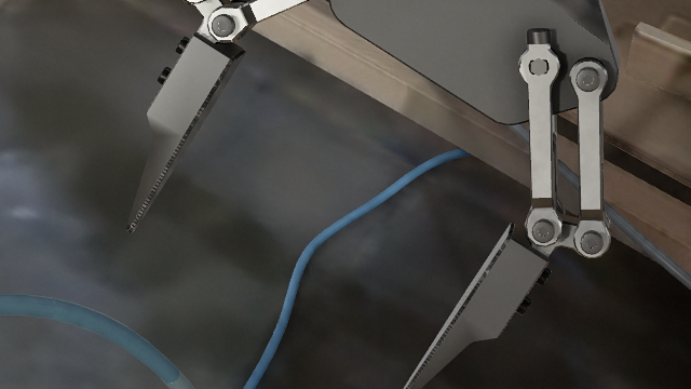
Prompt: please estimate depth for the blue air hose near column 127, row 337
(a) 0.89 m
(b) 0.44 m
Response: a

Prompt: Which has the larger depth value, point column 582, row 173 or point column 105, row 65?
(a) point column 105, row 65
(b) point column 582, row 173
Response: a

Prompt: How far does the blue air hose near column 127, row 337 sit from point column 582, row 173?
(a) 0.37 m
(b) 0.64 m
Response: a

